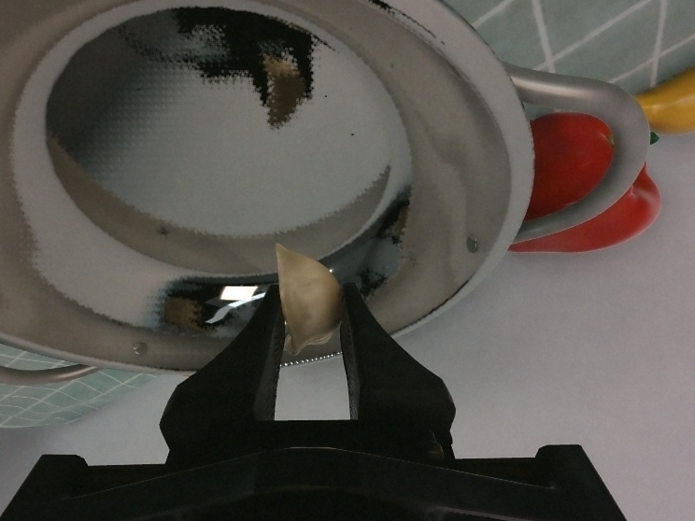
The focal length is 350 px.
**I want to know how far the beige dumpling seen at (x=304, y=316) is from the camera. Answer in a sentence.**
Seen from the camera, the beige dumpling seen at (x=304, y=316) lies at a depth of 137 millimeters.

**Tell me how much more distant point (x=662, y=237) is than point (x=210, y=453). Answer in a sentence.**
Behind point (x=210, y=453), at a greater camera distance, sits point (x=662, y=237), by 135 millimeters.

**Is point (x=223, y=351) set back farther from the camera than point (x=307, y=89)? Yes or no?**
no

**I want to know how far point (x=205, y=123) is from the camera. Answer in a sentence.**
The distance between the lens and point (x=205, y=123) is 168 millimeters.

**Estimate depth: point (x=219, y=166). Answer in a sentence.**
Along the camera's viewing axis, point (x=219, y=166) is 191 millimeters out.

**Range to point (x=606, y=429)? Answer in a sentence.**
From the viewpoint of this photo, point (x=606, y=429) is 195 millimeters away.

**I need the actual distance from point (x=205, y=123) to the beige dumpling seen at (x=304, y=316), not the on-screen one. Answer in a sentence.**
The segment joining point (x=205, y=123) and the beige dumpling seen at (x=304, y=316) has a length of 111 millimeters.

